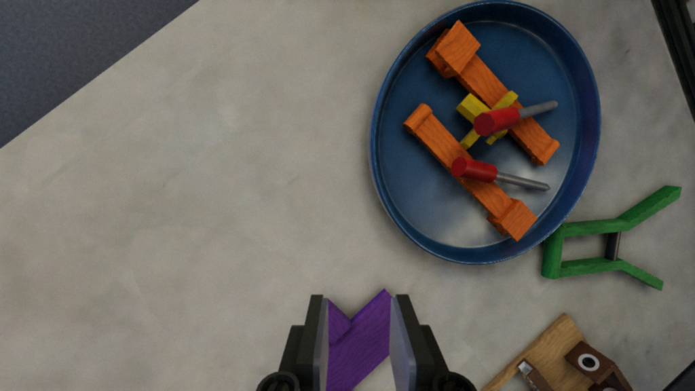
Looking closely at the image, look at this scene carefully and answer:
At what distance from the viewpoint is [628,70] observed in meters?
0.321

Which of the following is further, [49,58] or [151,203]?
[49,58]

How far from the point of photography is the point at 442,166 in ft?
0.924

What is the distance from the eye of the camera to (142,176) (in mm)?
240

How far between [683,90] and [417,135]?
14.33 inches

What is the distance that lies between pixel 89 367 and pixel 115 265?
102 mm

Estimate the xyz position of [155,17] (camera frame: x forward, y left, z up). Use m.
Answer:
(0.884, 0.611, 0.567)

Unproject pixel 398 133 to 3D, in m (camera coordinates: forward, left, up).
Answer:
(0.267, -0.049, 0.060)

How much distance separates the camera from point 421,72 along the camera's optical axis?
0.261 metres

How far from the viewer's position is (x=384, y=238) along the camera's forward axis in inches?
11.60

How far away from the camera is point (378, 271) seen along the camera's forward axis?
300 mm

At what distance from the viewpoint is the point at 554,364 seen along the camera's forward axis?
0.363 metres

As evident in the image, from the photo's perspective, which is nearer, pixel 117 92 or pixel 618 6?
pixel 117 92

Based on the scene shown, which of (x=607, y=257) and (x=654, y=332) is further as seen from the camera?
(x=654, y=332)

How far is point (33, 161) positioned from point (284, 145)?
19.7 centimetres

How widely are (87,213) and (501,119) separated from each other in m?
0.351

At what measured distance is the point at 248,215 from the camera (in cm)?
26.3

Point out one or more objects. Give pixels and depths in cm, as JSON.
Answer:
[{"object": "red-tipped metal rod", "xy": [487, 176], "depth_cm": 25.6}, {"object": "strut", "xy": [446, 51], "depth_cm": 24.0}]
